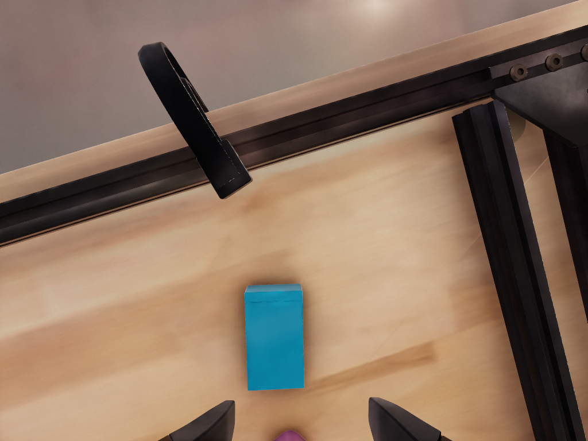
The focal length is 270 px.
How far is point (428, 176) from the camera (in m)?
0.171
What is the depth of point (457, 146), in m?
0.170
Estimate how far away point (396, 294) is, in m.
0.175
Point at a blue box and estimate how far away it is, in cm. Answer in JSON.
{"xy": [282, 349], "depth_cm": 15.8}
